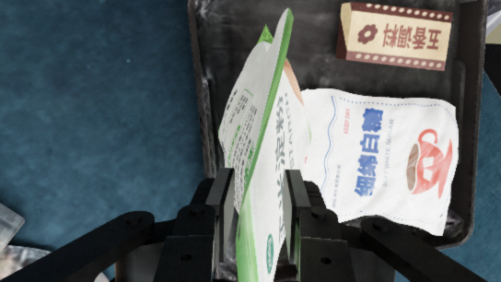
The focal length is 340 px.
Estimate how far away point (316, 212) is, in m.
0.109
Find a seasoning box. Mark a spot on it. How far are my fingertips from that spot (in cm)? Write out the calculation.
Where the fingertips would meet: at (259, 195), depth ≈ 14.8 cm
Seasoning box: at (407, 37), depth ≈ 32.1 cm
Ahead = object depth - fingertip depth = 32.1 - 14.8 = 17.3 cm
Right of the fingertips ≈ 13.5 cm
Down from the fingertips ≈ -9.9 cm
Total distance = √(ahead² + right² + down²) = √(17.3² + 13.5² + (-9.9)²) = 24.1 cm
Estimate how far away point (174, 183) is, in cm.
32.3
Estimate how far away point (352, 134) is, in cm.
32.9
